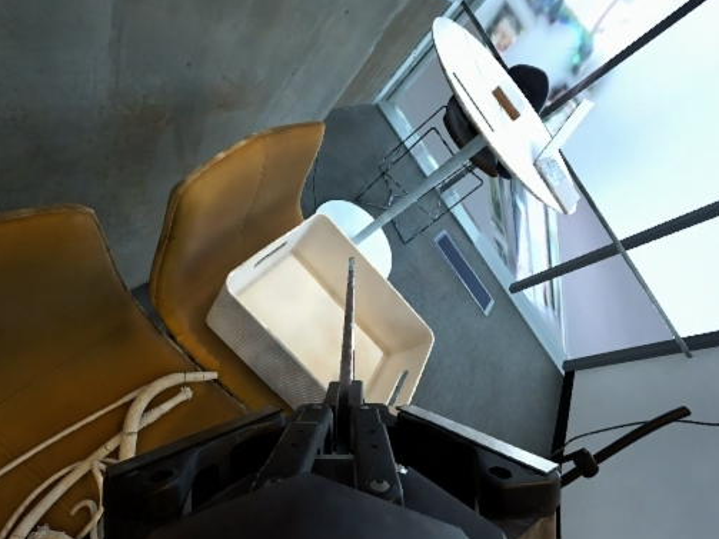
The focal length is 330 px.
Query: i need the depth for the brown rectangular block near 515,109
In cm, please. No need to be exact.
Result: about 121 centimetres
Query: i need the depth for the white rope near 52,496
In cm, please. No need to be exact.
Result: about 40 centimetres
Query: i need the depth for the round table near 521,145
In cm, please. No need to be exact.
Result: about 117 centimetres
